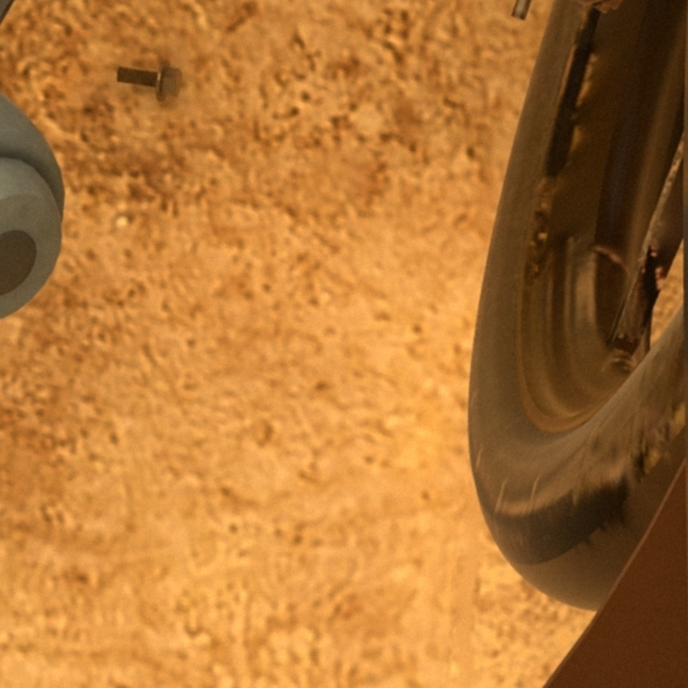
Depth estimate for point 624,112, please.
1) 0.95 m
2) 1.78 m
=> 2) 1.78 m
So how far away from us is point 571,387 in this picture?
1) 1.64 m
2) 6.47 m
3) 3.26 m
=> 1) 1.64 m
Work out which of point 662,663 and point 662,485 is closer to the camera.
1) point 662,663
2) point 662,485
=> 1) point 662,663
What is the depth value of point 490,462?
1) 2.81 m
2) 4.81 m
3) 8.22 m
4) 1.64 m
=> 4) 1.64 m
